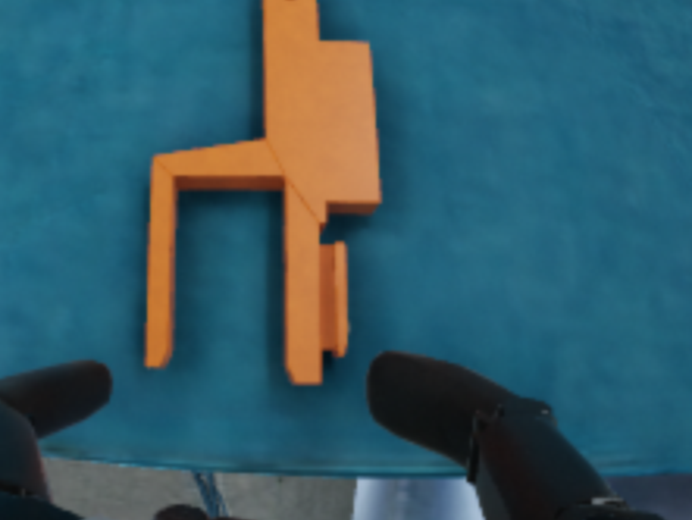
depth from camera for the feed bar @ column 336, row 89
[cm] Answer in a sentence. In this image, the depth of the feed bar @ column 336, row 89 is roughly 18.1 centimeters.
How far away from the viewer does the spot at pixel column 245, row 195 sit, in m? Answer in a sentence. Looking through the camera, the spot at pixel column 245, row 195 is about 0.183 meters away.
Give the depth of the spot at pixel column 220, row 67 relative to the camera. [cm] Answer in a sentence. The z-distance from the camera to the spot at pixel column 220, row 67 is 19.0 centimeters.
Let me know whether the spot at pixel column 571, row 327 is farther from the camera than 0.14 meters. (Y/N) Y
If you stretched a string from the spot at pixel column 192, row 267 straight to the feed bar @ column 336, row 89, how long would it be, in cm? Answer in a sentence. Measured in 3D, the distance from the spot at pixel column 192, row 267 to the feed bar @ column 336, row 89 is 6.5 centimeters.
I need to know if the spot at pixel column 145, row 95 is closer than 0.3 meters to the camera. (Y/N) Y
